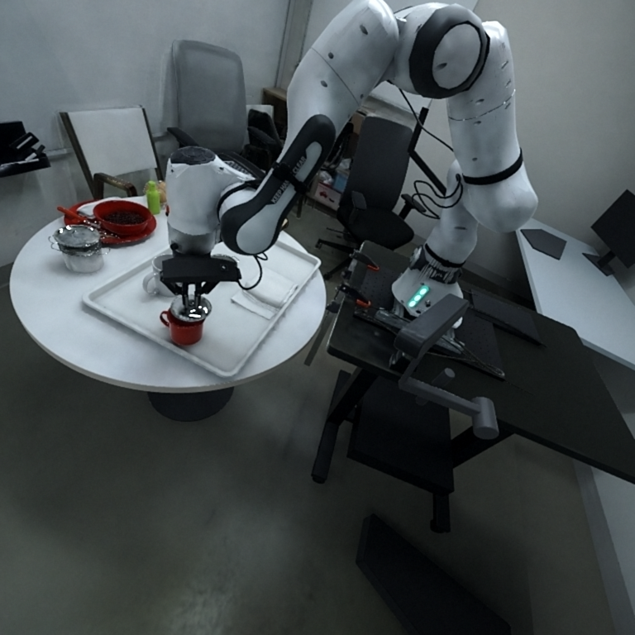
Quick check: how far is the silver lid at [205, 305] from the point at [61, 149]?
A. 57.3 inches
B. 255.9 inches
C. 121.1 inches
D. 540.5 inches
A
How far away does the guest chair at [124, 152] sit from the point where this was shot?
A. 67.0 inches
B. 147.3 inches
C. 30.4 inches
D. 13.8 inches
A
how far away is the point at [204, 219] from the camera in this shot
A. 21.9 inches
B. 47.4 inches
A
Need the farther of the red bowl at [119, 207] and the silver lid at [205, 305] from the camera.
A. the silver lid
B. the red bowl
B
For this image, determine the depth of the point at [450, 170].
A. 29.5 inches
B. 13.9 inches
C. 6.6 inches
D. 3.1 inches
A
